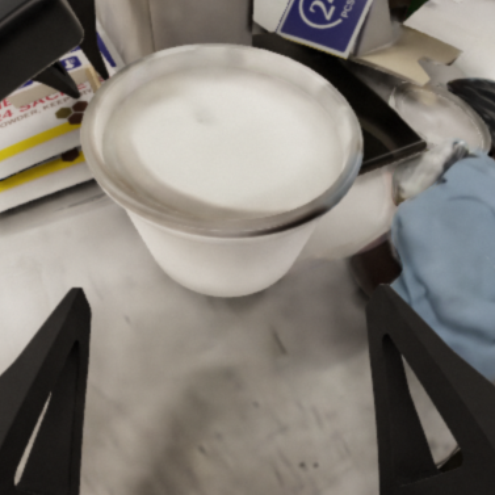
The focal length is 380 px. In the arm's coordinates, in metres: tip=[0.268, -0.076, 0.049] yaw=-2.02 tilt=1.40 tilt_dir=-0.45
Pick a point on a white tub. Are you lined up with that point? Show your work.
White tub: pixel (198, 189)
Where the gripper would land if lowered straight down: (223, 343)
Gap right in the picture ~ -0.011 m
Gap up in the picture ~ 0.028 m
Picture right, in the arm's axes = (cos(yaw), sin(yaw)) = (cos(-2.02), sin(-2.02)) = (-0.434, -0.901)
Picture up, in the arm's axes = (-sin(yaw), cos(yaw)) = (0.901, -0.434)
Move = gap right * picture right + gap up * picture up = -0.011 * (-0.434, -0.901) + 0.028 * (0.901, -0.434) = (0.030, -0.002) m
Goal = tip + move = (0.268, -0.076) + (0.030, -0.002) = (0.298, -0.078) m
Distance to move = sqrt(0.030**2 + (-0.002)**2) = 0.030 m
Lined up (within 0.02 m)? 0.030 >= 0.02, so no
